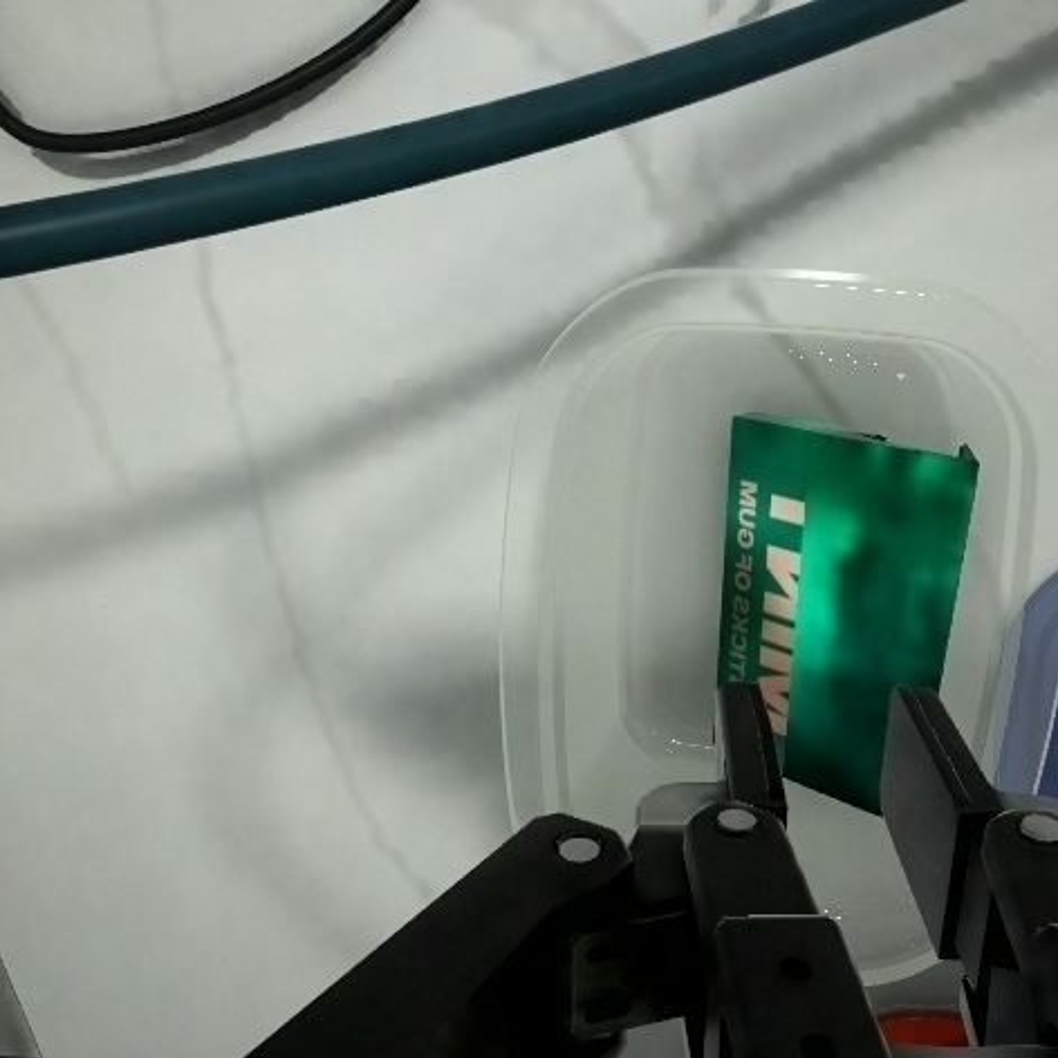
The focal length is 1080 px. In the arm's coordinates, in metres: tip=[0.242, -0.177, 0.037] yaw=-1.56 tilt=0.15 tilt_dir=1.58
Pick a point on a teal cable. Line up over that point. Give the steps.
Teal cable: at (559, 122)
Where the gripper would land: (817, 548)
Gap right in the picture ≈ -0.044 m
Gap up in the picture ≈ 0.091 m
Picture right, in the arm's axes = (cos(yaw), sin(yaw)) = (cos(-1.56), sin(-1.56)) = (0.011, -1.000)
Picture up, in the arm's axes = (-sin(yaw), cos(yaw)) = (1.000, 0.011)
Move = gap right · picture right + gap up · picture up = -0.044 · (0.011, -1.000) + 0.091 · (1.000, 0.011) = (0.091, 0.045) m
Goal = tip + move = (0.242, -0.177) + (0.091, 0.045) = (0.333, -0.132) m
Length of the move = √(0.091² + 0.045²) = 0.102 m
Lined up before moving (within 0.02 m)? 0.102 ≥ 0.02, so no
